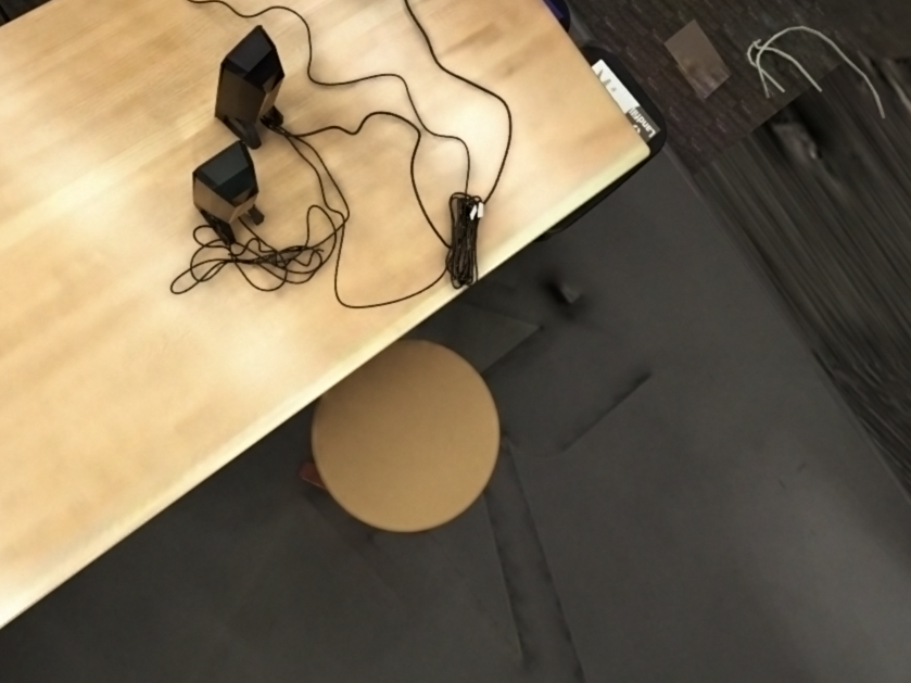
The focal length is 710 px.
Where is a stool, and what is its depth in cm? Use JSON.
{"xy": [413, 477], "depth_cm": 122.1}
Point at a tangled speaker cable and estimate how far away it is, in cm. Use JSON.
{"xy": [479, 213], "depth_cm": 92.4}
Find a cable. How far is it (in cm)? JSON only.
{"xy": [231, 254], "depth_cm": 85.9}
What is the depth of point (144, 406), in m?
0.849
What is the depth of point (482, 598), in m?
1.884
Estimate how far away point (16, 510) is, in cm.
80.9
